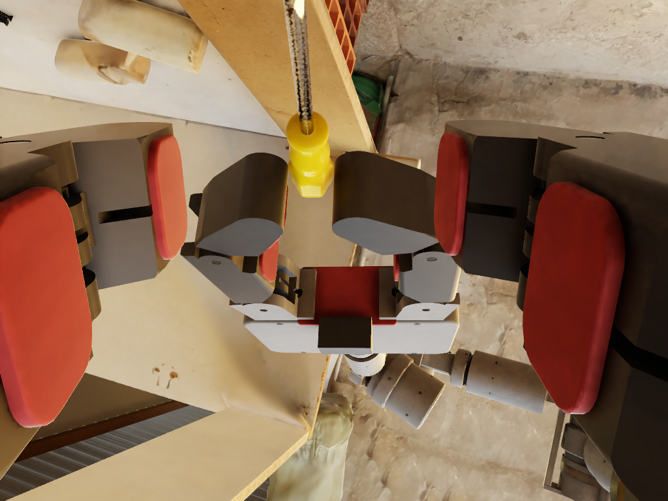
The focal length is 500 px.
- Next: the spot at pixel <248, 293> or the spot at pixel <259, 200>, which is closer to the camera?
- The spot at pixel <259, 200>.
- How far into the scene is the yellow screwdriver at pixel <312, 179>, counting from the camera?
- 242 mm.
- The spot at pixel <528, 286> nearer to the lens than the spot at pixel <614, 312>? (yes/no)
- No.
- What distance is the spot at pixel <473, 367> from the camera at?
- 825 mm.
- Depth of the spot at pixel <511, 411> from the viewer?
- 1751 mm.
